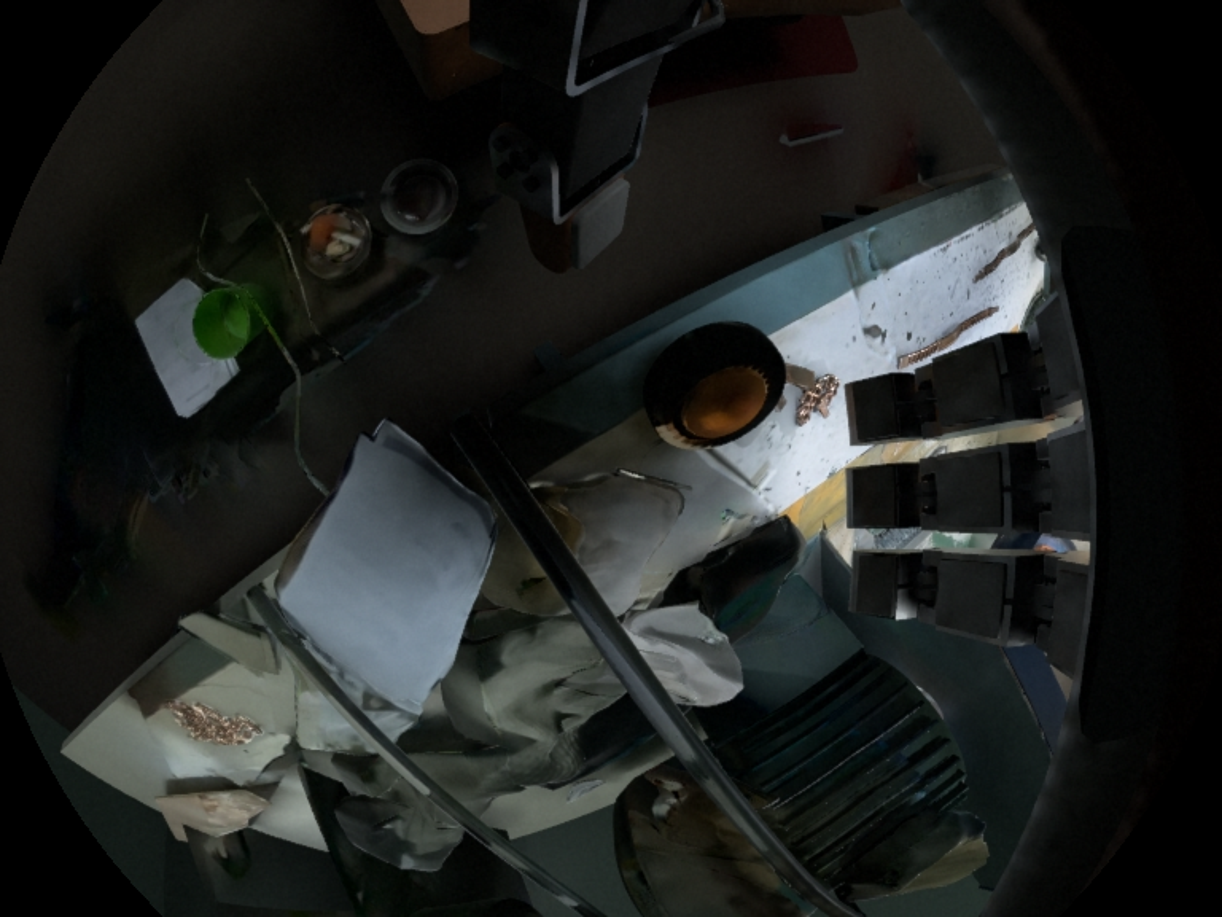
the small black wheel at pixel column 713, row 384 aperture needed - 7.0 cm.
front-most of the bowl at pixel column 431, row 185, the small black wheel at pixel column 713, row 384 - The small black wheel.
